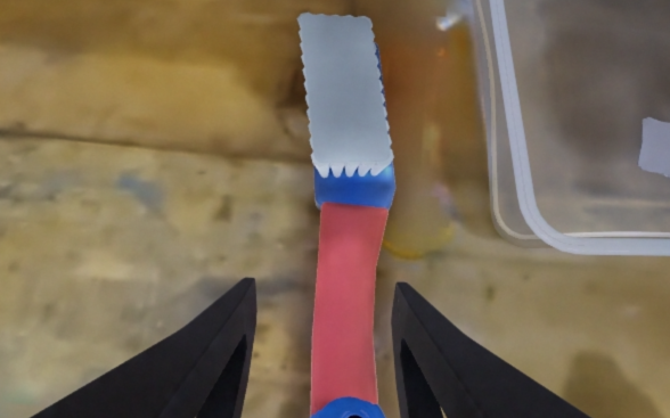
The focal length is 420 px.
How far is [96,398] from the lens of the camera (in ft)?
0.188

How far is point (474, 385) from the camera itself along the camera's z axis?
0.208 ft

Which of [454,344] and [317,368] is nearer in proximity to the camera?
[454,344]

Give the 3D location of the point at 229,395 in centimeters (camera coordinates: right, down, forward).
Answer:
(-2.4, 4.2, 9.7)

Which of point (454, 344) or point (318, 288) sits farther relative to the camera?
point (318, 288)

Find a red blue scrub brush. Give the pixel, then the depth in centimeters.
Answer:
(357, 144), 13.6 centimeters

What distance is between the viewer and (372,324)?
14.1 centimetres

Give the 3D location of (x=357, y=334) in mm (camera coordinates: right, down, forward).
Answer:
(7, 41, 139)

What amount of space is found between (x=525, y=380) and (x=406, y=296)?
0.038 metres

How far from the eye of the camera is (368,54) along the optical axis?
0.146 m

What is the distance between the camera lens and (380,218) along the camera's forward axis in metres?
0.150

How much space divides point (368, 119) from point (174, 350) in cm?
9.4

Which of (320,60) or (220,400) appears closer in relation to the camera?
(220,400)

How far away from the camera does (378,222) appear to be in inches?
5.89

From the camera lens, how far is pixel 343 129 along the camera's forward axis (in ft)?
0.451

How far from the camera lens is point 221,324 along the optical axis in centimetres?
8.2

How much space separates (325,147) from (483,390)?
90mm

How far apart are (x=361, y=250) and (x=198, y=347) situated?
0.267ft
